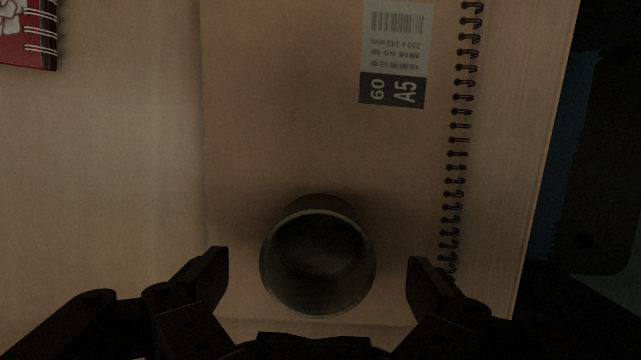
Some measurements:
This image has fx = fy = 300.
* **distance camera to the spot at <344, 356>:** 7.6 centimetres
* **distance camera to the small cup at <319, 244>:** 18.0 centimetres
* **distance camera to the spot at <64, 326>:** 8.0 centimetres
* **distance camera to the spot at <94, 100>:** 18.8 centimetres
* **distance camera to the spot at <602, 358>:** 30.1 centimetres
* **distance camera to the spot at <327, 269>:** 18.3 centimetres
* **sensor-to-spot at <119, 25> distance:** 18.0 centimetres
